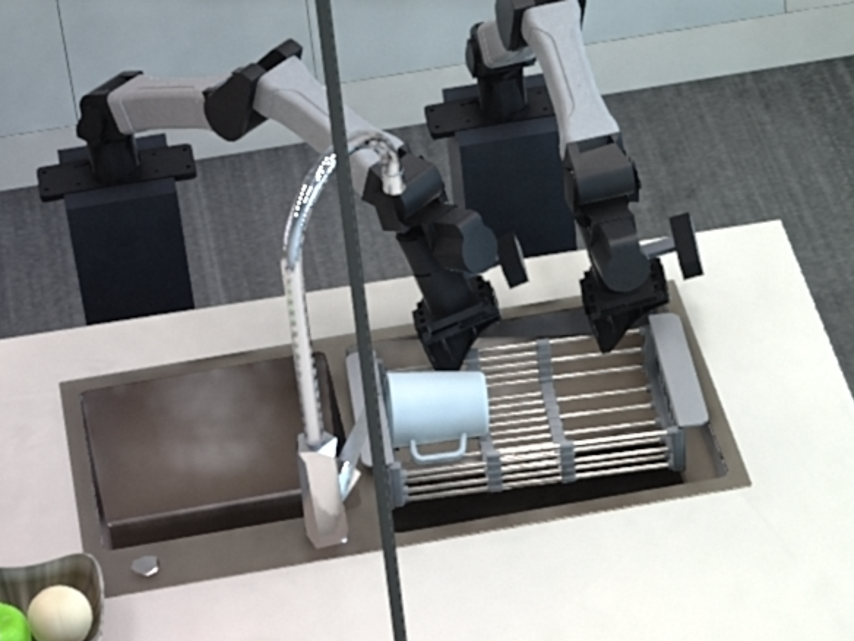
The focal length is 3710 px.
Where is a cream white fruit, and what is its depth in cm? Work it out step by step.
Location: (53, 613)
Edges: (38, 595), (83, 640)
Size in pixels = sqrt((83 - 38)**2 + (640 - 595)**2) = 64 px
Real size ~ 6.9 cm
Distance = focal length * real size / size in pixels = 3710 * 6.9 / 64 = 400.0 cm
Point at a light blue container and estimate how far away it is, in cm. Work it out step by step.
Location: (430, 417)
Edges: (437, 371), (437, 462)
Size in pixels = 462 - 371 = 91 px
Real size ~ 10.6 cm
Distance = focal length * real size / size in pixels = 3710 * 10.6 / 91 = 432.2 cm
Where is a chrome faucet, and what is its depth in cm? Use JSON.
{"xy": [322, 474], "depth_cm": 406.9}
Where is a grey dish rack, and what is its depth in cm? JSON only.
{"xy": [677, 378], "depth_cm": 431.0}
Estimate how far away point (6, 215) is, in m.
6.128
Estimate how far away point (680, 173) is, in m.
6.089
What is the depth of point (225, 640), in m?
4.014
